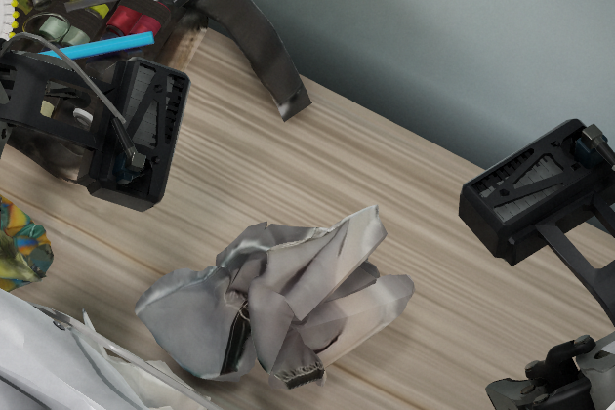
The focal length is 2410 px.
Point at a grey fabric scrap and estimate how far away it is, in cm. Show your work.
Location: (339, 296)
Edge pixels: (181, 367), (367, 258)
Size in the image = sqrt((367 - 181)**2 + (367 - 258)**2) = 216 px
Actual size ~ 12.1 cm
Distance = focal length * actual size / size in the image = 2410 * 12.1 / 216 = 135.0 cm
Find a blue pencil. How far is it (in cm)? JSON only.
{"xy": [119, 45], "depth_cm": 139.4}
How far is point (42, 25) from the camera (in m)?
1.41
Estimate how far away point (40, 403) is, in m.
0.78
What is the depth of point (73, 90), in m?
1.25
